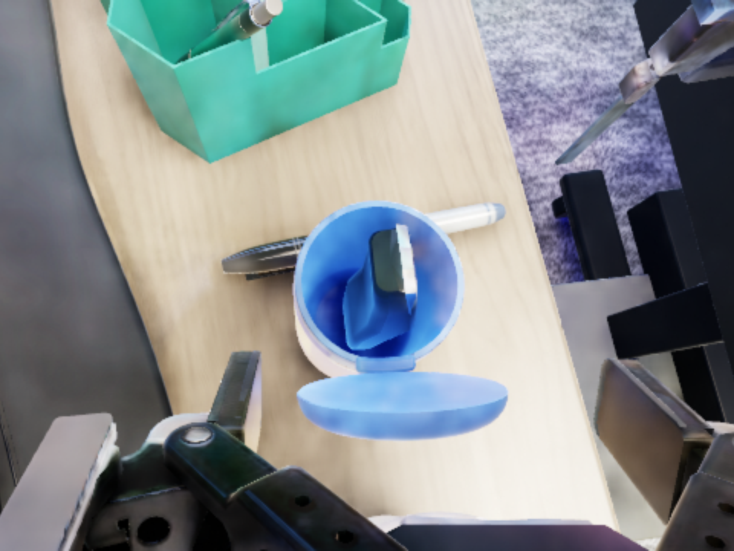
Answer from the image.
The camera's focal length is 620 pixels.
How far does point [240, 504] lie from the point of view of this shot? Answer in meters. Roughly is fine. 0.09 m
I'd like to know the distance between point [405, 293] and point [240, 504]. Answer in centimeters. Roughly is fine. 13 cm
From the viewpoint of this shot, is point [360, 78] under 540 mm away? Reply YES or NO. YES
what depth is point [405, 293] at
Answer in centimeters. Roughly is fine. 21 cm
